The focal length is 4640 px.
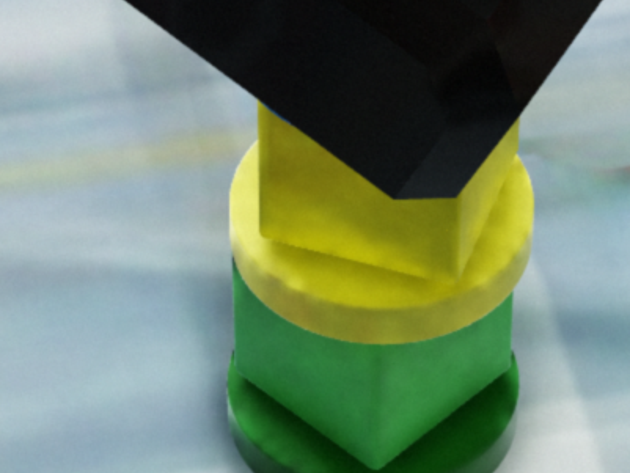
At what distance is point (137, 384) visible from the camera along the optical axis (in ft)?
2.317

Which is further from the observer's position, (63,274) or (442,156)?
(63,274)

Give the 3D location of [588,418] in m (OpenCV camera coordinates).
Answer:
(0.041, 0.028, 0.701)

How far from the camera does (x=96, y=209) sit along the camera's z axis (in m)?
0.732

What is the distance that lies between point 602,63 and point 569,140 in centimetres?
1.9

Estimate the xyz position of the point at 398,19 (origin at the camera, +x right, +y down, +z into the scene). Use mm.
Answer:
(9, -23, 499)

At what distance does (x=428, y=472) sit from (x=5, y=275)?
3.17 inches

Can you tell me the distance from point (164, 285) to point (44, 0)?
69mm

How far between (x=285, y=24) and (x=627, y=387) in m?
0.210

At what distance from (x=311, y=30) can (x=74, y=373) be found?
211 millimetres

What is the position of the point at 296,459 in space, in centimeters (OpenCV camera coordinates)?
(-0.3, 3.3, 68.5)

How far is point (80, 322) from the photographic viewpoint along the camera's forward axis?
0.716m

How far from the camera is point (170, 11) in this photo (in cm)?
51.4

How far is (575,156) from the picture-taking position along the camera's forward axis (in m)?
0.740

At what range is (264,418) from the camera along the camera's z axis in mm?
691

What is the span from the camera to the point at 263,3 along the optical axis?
0.506 metres

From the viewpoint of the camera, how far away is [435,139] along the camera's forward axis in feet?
1.662

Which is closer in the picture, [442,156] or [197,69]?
[442,156]

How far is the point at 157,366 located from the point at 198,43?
19.8cm

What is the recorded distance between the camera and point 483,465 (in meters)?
0.688
